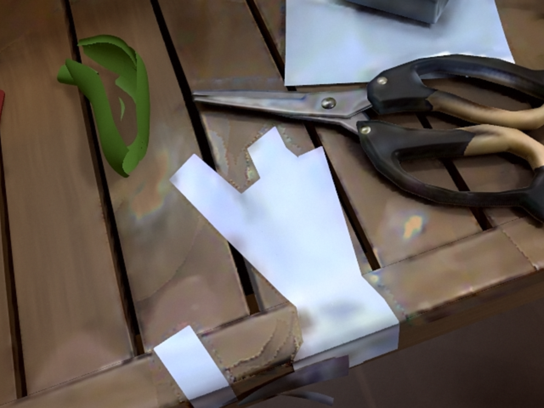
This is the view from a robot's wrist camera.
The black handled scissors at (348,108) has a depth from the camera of 324mm.
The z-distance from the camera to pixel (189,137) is 337mm.
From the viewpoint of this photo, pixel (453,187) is 301mm away.
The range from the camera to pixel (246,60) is 362mm.
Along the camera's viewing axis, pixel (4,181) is 349mm out.
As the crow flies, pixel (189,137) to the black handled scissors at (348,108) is 82mm.
